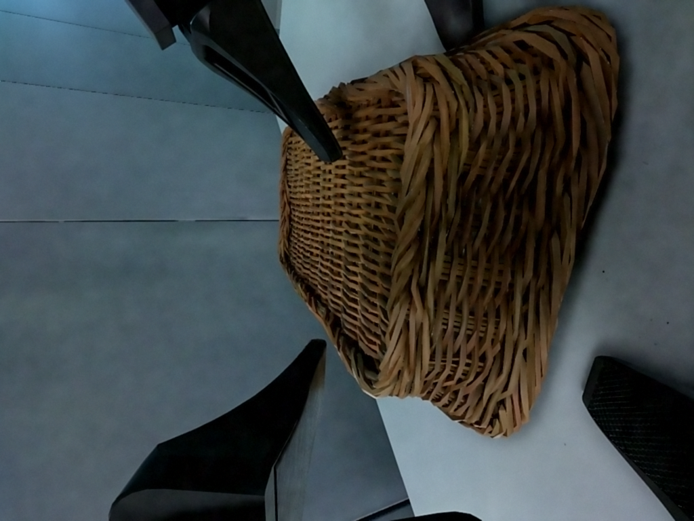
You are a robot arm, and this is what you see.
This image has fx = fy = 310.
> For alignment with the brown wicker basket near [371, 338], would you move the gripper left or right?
left
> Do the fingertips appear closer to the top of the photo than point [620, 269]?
no
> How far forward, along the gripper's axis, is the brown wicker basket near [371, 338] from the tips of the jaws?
4.2 cm
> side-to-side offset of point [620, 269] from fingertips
right by 5.5 cm
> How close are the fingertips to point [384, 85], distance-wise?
11.3 cm
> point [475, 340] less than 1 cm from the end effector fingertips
no
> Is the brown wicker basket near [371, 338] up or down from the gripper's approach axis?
down
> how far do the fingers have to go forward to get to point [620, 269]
0.5 cm
